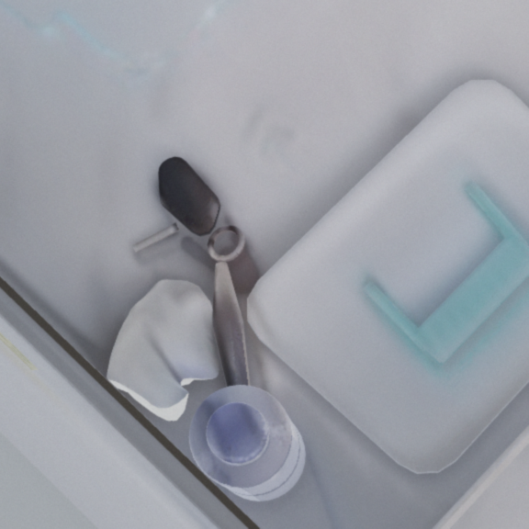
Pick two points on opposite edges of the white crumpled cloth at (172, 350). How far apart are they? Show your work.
True size: about 7.0 cm
Endpoints: (129, 311), (203, 379)
Apparent size = sqrt((203 - 129)^2 + (379 - 311)^2) = 100 px
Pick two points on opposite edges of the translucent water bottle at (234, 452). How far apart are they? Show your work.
True size: about 6.4 cm
Endpoints: (203, 472), (289, 417)
Apparent size = sqrt((289 - 203)^2 + (472 - 417)^2) = 102 px
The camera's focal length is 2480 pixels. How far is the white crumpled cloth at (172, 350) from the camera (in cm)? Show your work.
Distance = focal length * true size / apparent size = 2480 * 7.0 / 100 = 173.6 cm
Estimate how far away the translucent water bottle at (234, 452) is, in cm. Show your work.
Distance = focal length * true size / apparent size = 2480 * 6.4 / 102 = 155.6 cm
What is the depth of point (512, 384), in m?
1.71
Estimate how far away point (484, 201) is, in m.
1.72
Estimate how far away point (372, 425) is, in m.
1.71
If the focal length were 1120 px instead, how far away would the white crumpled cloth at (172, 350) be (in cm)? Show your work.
Distance = focal length * true size / apparent size = 1120 * 7.0 / 100 = 78.4 cm
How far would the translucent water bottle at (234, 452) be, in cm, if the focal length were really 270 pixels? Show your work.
Distance = focal length * true size / apparent size = 270 * 6.4 / 102 = 16.9 cm
